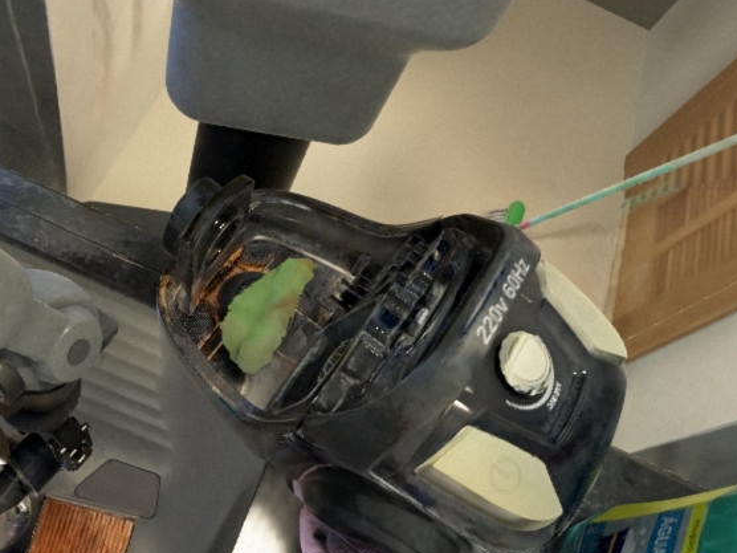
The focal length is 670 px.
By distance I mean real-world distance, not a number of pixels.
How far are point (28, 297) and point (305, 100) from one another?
306mm

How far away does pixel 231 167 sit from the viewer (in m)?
0.73

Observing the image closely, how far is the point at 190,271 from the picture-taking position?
58.4 cm

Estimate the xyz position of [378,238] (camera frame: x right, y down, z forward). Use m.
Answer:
(0.007, -0.039, 0.694)

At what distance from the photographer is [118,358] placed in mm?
738

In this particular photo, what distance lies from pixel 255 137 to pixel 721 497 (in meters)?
0.51

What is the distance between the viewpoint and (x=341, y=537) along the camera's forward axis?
0.54 m

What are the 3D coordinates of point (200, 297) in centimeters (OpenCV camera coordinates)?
(-17.2, 2.1, 66.6)

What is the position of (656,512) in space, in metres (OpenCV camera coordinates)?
(0.241, 0.201, 0.603)

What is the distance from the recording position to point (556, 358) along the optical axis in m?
0.55

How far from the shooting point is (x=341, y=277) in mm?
732

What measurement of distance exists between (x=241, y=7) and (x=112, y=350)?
0.42m

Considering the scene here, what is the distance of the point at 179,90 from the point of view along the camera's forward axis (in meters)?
0.61

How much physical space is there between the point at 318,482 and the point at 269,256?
0.26m

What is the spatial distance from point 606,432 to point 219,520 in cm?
44.6

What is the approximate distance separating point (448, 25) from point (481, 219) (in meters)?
0.16

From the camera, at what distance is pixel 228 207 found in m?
0.59

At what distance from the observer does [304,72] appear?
586 millimetres
